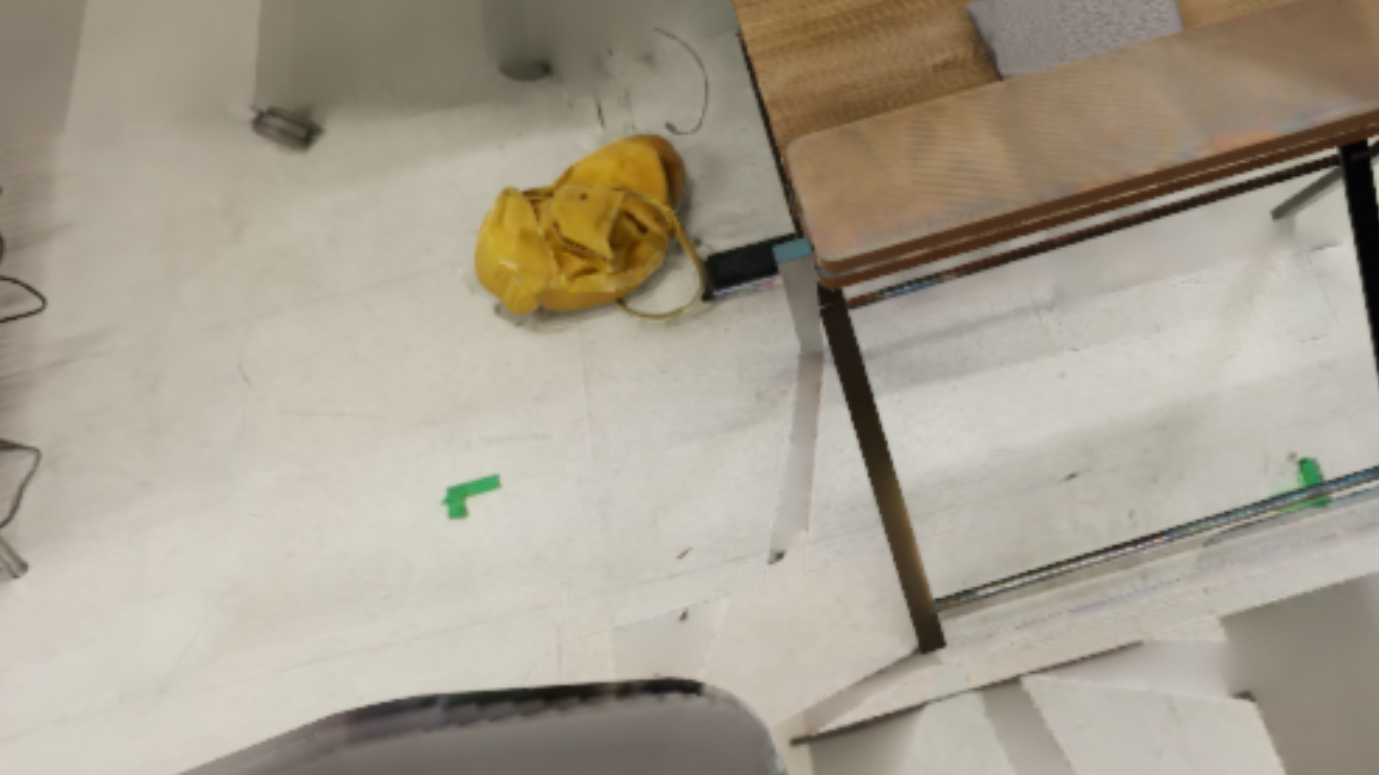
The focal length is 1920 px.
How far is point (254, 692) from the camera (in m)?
2.344
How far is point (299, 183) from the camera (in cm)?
296.1
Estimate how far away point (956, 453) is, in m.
2.409
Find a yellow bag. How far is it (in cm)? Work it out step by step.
Location: (582, 248)
Edge pixels: (480, 228), (684, 228)
Size in pixels = 684 - 480 = 204 px
Physical size ≈ 28.2 cm
Depth = focal length × physical size / size in pixels = 1920 × 28.2 / 204 = 265.4 cm
